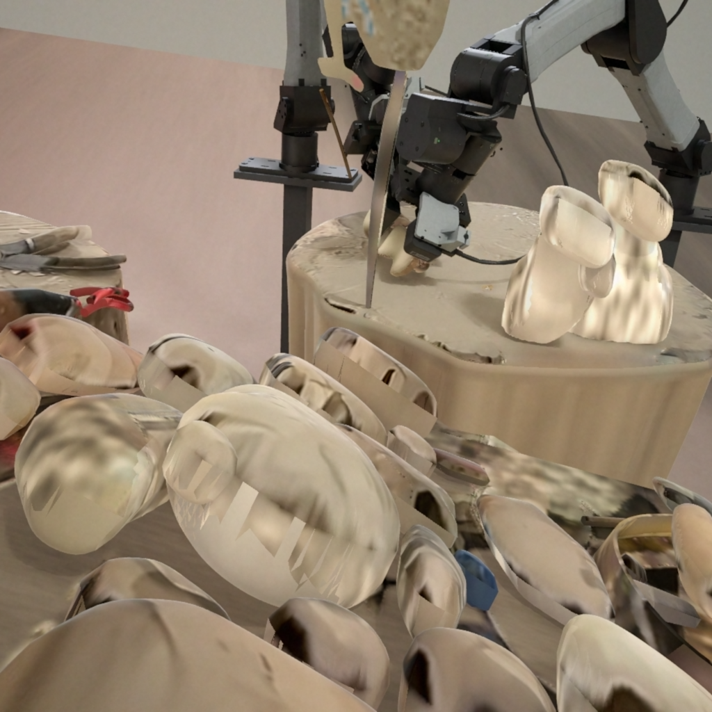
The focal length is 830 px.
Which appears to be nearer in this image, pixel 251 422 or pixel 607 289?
pixel 251 422

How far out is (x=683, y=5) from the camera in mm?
1066

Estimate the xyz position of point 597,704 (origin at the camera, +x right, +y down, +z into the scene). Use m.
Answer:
(0.135, 0.195, 0.462)

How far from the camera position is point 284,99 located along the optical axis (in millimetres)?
1339

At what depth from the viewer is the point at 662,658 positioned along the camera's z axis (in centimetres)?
51.7

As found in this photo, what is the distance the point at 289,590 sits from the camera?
0.530 metres

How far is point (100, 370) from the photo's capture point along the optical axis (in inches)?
29.85

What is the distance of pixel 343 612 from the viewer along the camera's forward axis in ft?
1.735

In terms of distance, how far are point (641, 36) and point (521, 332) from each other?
0.436 metres

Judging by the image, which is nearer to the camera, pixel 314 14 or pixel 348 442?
pixel 348 442

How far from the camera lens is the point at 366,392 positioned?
84.1cm

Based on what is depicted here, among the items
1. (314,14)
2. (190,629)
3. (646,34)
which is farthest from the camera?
(314,14)

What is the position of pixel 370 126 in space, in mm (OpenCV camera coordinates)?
(19, -302, 1088)

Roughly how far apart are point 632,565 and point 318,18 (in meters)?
0.986

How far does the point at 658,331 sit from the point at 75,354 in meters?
0.609

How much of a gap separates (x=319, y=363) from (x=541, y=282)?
0.247m

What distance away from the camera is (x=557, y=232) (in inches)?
31.75
